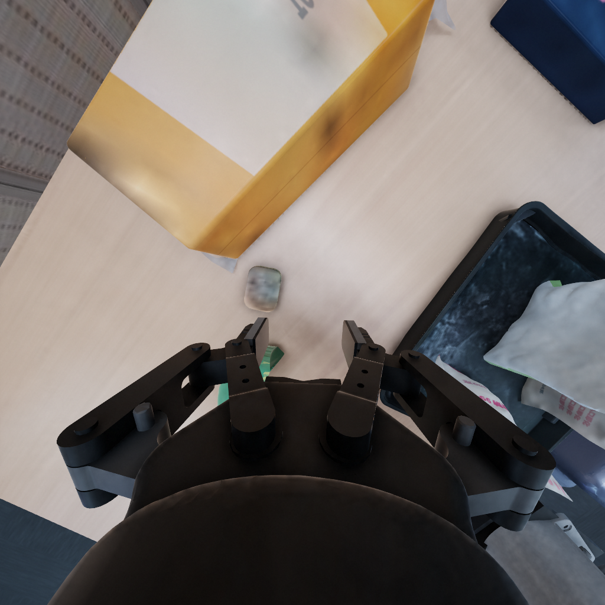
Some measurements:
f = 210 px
Estimate the camera's range to the point at column 252, row 130. Use a full sentence.
Relative to the camera, the point at column 252, row 130 sits at a depth of 16.2 cm.
how far away is the yellow tissue pack near column 237, row 96 from the camera in this shot
Use a full sentence.
In camera coordinates, the yellow tissue pack near column 237, row 96 has a depth of 15.6 cm.
Is the point at column 523, row 56 farther from the camera than the point at column 289, row 103, or is it the other way around? Use a full sentence.
Of the pair the point at column 523, row 56 and the point at column 289, row 103, the one farther out is the point at column 523, row 56.
the camera and the point at column 175, row 25 less than 30 cm apart?
yes
Looking at this photo, what's the depth of the point at column 275, row 127? Use a full sentence.
In this image, the depth of the point at column 275, row 127 is roughly 16.2 cm.
How much farther into the scene does the point at column 409, row 198 lie than the point at column 342, row 104? Use a full sentence.
The distance from the camera to the point at column 409, row 198 exceeds that to the point at column 342, row 104 by 7.1 cm.
Q: distance between the point at column 289, row 103 and the yellow tissue pack near column 237, row 96? Use a full sentence.
Measured in 3D, the distance from the point at column 289, row 103 to the yellow tissue pack near column 237, row 96 is 3.9 cm.
Distance, the point at column 275, row 127 to the point at column 252, row 130? Use a full sentence.
The point at column 252, row 130 lies at a distance from the point at column 275, row 127 of about 1.8 cm.
